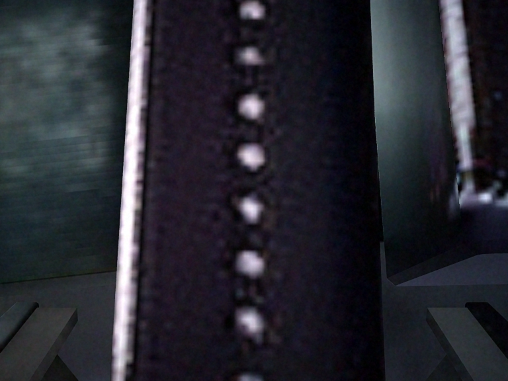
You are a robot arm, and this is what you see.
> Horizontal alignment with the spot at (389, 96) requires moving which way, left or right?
right
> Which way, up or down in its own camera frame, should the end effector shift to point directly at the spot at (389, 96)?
up
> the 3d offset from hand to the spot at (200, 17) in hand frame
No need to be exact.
left by 1 cm, up by 6 cm, forward by 1 cm
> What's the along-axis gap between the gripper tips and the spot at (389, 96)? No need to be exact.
5 cm
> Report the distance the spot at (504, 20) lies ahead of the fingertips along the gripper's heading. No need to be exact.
1 cm
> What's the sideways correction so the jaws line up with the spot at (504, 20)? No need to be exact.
right by 5 cm
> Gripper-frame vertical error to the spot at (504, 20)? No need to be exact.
up by 6 cm
